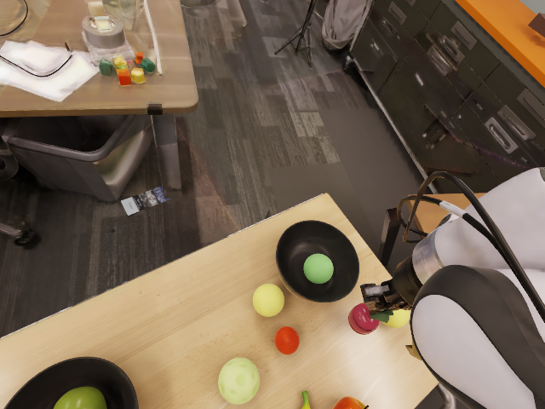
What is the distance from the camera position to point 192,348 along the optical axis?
1.712 feet

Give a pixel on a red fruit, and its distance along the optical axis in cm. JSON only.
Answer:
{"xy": [289, 339], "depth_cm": 51.2}

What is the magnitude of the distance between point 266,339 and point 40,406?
0.345 meters

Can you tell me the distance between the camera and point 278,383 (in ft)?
1.711

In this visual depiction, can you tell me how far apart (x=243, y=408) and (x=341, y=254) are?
1.099ft

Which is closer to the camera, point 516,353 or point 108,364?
point 516,353

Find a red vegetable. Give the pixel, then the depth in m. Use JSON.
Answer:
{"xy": [368, 321], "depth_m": 0.535}

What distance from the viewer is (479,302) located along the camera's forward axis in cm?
20.6

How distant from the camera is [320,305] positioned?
2.000 ft

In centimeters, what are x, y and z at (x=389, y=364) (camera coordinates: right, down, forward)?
(22.4, 30.5, 57.8)

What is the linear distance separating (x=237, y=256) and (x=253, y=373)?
0.226m

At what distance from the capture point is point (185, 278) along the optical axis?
58.1cm

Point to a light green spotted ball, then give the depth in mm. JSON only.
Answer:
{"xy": [237, 384], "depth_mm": 452}

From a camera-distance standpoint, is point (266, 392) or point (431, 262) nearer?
point (431, 262)

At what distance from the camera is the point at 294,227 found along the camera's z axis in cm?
62.8

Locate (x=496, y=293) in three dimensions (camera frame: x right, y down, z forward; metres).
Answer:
(0.151, 0.060, 0.205)

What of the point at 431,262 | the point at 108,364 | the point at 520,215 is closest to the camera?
the point at 520,215

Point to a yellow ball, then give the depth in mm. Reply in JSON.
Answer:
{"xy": [266, 298], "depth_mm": 537}

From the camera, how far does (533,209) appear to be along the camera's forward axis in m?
0.246

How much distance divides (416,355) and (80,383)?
0.477m

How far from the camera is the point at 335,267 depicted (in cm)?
65.0
